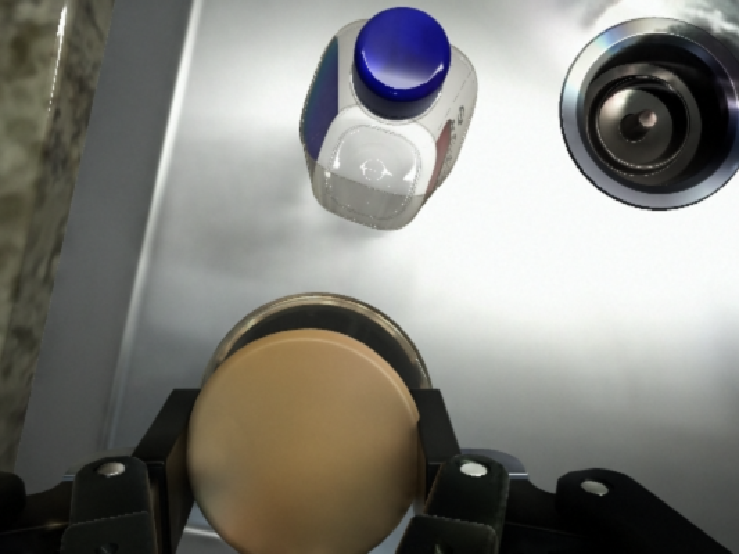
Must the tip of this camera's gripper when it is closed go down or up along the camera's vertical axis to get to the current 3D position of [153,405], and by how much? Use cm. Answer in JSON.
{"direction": "down", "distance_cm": 3.7}

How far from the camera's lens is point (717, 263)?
0.400 m

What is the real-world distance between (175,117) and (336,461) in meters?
0.299

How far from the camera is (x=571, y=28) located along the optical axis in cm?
40.4

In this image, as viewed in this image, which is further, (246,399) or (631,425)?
(631,425)

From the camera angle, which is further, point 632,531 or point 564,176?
point 564,176

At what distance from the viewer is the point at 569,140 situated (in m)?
0.399

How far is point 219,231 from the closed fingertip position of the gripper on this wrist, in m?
0.241

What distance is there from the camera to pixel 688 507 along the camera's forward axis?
39.0 cm

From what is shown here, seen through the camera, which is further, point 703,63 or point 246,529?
point 703,63

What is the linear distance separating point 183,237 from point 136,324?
5.6 centimetres

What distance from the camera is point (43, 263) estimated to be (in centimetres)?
23.1

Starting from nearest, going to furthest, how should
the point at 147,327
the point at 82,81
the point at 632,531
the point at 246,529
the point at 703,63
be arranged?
the point at 632,531
the point at 246,529
the point at 82,81
the point at 147,327
the point at 703,63

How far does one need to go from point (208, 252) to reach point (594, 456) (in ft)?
0.818

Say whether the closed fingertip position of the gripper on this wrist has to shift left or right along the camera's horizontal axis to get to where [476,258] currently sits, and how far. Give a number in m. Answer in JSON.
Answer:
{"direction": "right", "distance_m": 0.076}

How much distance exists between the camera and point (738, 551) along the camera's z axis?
0.389 meters

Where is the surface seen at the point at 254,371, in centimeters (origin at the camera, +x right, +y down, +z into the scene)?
(-2.4, 2.0, 13.9)

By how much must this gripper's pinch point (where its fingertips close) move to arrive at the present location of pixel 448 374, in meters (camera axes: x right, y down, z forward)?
(0.060, 0.020, 0.225)

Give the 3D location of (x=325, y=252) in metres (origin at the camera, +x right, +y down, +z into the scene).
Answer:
(-0.026, -0.014, 0.388)

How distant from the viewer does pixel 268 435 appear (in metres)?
0.138

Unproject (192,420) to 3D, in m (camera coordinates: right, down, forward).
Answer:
(-0.037, 0.030, 0.138)

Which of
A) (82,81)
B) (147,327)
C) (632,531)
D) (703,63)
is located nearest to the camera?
(632,531)

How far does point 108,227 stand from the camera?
1.087 feet

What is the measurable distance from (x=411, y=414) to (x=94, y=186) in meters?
0.223

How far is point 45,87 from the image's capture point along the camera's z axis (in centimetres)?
21.6

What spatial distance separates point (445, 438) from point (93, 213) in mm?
235

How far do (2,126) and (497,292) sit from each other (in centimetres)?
26.9
